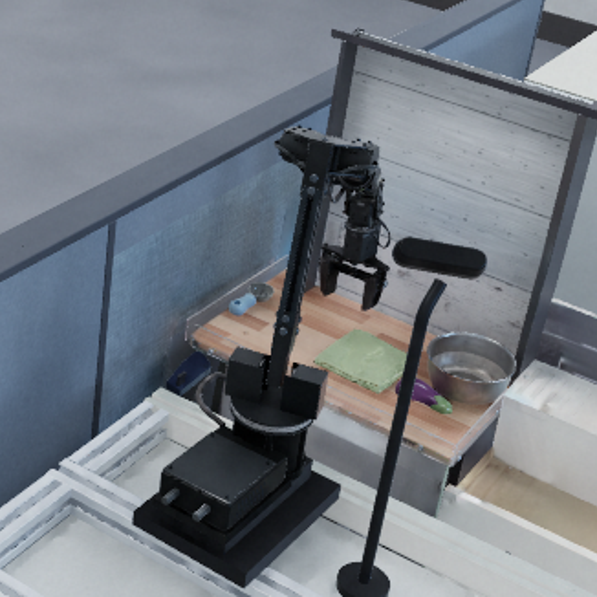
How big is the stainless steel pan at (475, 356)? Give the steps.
Actual size ~ 11.9 cm
Edges: (428, 368), (516, 368)
Apparent size = 516 - 428 = 88 px
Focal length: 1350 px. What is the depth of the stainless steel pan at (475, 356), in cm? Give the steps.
Distance from the camera = focal length * actual size / apparent size = 1350 * 11.9 / 88 = 182.6 cm
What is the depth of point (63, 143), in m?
3.584
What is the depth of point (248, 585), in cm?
142.5
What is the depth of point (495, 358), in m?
1.798
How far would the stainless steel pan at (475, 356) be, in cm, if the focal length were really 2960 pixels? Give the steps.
Distance from the camera = focal length * actual size / apparent size = 2960 * 11.9 / 88 = 400.3 cm
